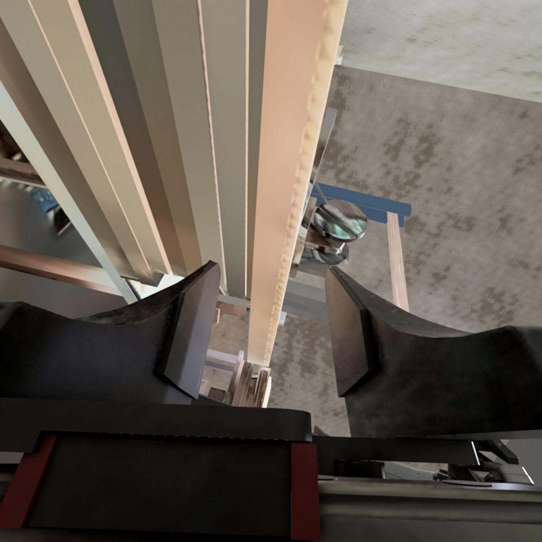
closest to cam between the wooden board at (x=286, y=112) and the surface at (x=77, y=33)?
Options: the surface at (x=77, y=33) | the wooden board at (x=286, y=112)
the wooden board at (x=286, y=112)

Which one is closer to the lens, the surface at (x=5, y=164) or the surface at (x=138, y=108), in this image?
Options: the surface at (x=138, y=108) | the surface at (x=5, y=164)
the surface at (x=138, y=108)

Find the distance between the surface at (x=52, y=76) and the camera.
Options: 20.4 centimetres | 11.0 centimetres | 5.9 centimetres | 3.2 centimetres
11.0 centimetres

